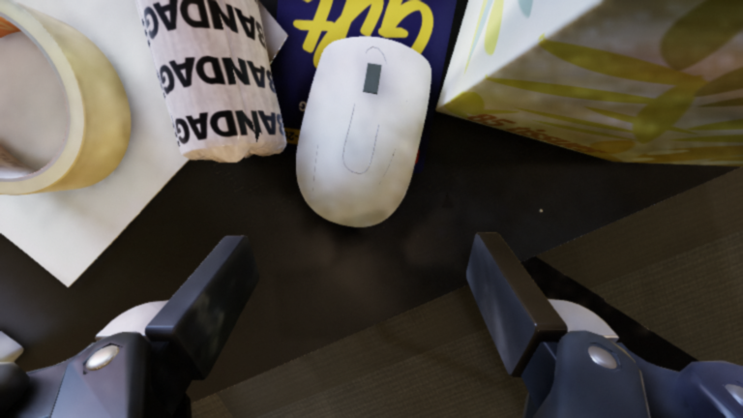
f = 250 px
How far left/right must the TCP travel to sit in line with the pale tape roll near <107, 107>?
0.133 m to the left

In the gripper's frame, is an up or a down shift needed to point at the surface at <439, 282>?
down

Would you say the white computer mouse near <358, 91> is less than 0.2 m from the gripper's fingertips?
yes

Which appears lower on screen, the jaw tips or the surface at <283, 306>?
the surface at <283, 306>

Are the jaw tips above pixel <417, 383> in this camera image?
yes

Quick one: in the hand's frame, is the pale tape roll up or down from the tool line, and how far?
0.041 m up

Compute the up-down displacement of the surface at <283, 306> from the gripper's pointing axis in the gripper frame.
0.082 m down

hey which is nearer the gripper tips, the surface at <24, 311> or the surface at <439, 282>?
the surface at <439, 282>

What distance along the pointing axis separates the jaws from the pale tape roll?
0.057 m

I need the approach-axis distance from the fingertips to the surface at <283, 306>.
0.034 m

